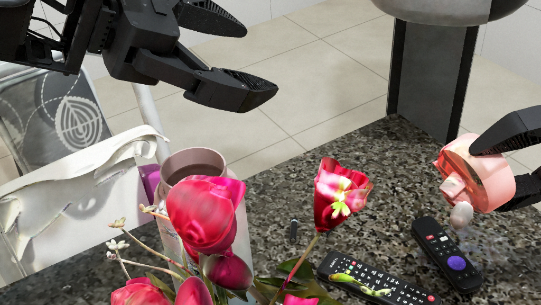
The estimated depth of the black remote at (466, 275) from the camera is 736 mm.
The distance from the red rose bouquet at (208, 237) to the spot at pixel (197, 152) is 283 mm.
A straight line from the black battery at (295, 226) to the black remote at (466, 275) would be 251 mm long.
